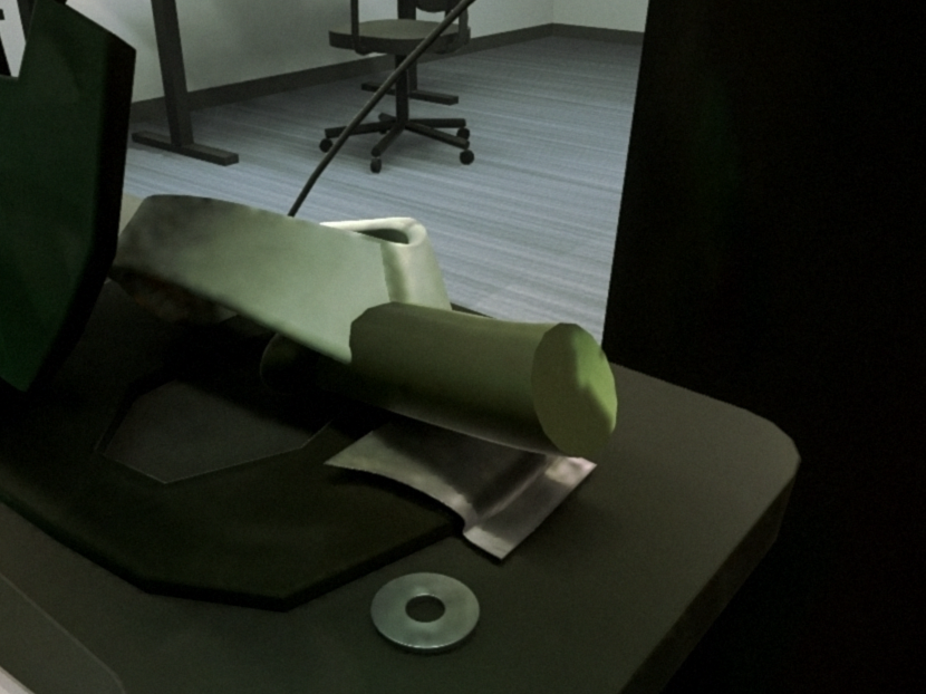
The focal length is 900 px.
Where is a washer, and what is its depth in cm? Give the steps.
Pixel: (403, 587)
Opposite edges: (370, 613), (479, 613)
Size in pixels = 479 − 370 = 109 px
Actual size ≈ 1.9 cm
Distance = focal length × actual size ÷ size in pixels = 900 × 1.9 ÷ 109 = 15.7 cm
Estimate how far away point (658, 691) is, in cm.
16.7
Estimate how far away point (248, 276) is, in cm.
20.4
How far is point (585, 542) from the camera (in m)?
0.178
